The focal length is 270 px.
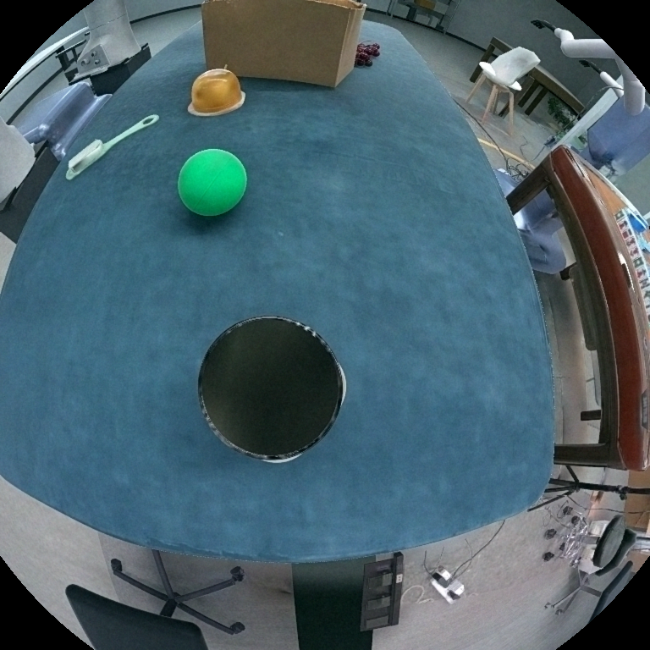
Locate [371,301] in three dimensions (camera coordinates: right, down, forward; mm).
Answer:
(41, -21, 241)

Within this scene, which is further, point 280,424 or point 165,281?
point 165,281

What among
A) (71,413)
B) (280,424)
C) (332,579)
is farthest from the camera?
(332,579)

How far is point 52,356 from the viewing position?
0.178m

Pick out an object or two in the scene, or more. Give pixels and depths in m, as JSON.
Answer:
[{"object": "light green brush", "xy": [81, 165], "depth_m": 0.230}, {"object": "dark red grapes", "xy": [359, 61], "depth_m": 0.369}, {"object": "green ball", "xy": [203, 184], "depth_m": 0.190}, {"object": "orange jelly cup", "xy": [212, 92], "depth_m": 0.255}]

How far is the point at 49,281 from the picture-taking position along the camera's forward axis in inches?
7.68

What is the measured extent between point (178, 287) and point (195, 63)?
53.9 cm

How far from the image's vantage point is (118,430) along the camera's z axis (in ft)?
0.581

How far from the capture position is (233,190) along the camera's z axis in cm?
20.7

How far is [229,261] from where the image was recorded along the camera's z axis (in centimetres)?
23.2

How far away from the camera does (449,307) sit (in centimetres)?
25.3

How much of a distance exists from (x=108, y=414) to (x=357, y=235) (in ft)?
0.942

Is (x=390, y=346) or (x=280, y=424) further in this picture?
(x=390, y=346)

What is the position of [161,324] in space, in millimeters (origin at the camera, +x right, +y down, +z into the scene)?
(-141, 0, 208)

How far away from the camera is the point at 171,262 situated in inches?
8.78

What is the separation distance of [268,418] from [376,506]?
0.508 feet

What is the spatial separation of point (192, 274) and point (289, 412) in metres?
0.171

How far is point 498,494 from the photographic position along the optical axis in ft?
0.684
